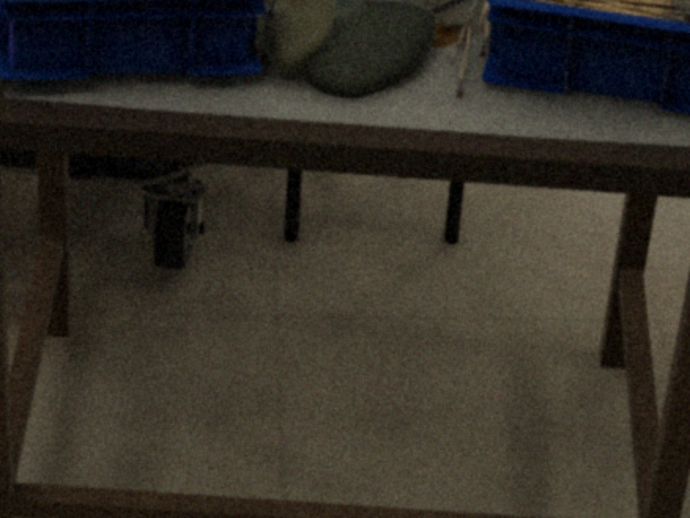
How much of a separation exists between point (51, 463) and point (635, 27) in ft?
3.787

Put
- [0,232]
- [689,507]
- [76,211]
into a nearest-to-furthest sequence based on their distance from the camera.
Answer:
[0,232] → [689,507] → [76,211]

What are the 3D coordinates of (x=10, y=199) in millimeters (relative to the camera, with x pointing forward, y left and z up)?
(3804, 549, 98)

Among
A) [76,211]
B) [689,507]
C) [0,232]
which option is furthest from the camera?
[76,211]

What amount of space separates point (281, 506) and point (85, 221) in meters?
0.930

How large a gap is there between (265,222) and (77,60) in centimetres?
118.3

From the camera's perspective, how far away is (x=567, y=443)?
3.414 m

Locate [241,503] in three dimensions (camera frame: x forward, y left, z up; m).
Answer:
(2.991, 0.133, -0.315)

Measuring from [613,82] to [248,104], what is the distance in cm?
42.3

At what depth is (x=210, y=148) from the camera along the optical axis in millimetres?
2610

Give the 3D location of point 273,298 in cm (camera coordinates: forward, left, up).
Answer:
(364.0, 11.2, -6.2)

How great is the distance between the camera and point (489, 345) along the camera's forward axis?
3579mm

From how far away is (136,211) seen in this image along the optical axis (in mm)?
3796

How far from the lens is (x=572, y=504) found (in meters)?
3.313

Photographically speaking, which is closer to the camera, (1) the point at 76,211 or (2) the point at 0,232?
(2) the point at 0,232

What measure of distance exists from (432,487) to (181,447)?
36.7 cm

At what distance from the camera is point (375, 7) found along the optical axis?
108.69 inches

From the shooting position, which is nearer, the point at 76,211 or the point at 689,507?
the point at 689,507

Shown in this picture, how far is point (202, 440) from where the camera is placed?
11.073ft

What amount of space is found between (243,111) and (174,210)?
942mm

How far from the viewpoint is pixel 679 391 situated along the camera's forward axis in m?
2.813

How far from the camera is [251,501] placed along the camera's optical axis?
2995 mm

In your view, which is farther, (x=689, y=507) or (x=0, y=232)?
(x=689, y=507)
